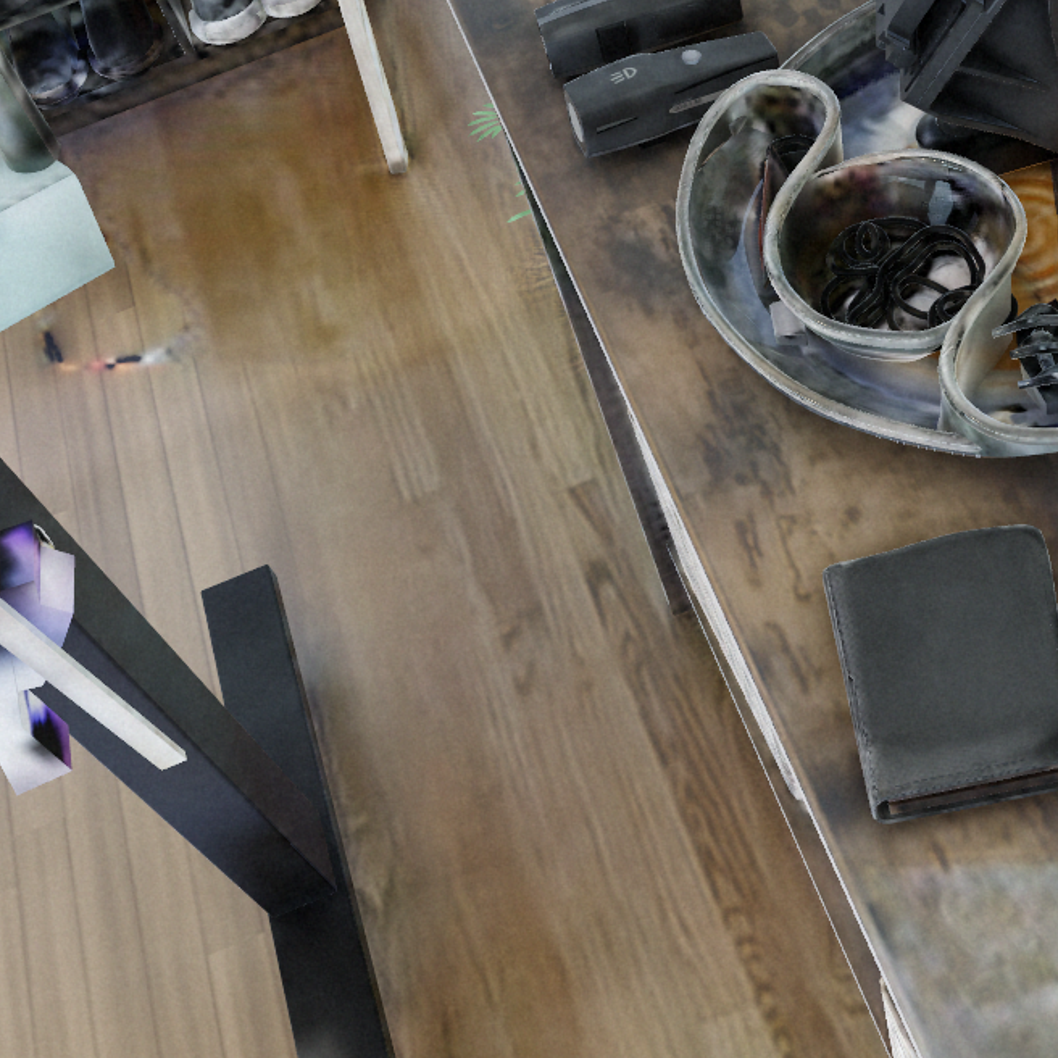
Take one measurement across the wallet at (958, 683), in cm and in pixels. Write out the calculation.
Actual span ≈ 10.4 cm
Edge pixels: (930, 538), (983, 806)
Apparent span = √((983 − 930)² + (806 − 538)²) = 273 px
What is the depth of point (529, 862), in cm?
140.0
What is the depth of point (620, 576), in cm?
155.1
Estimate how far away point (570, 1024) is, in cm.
131.1
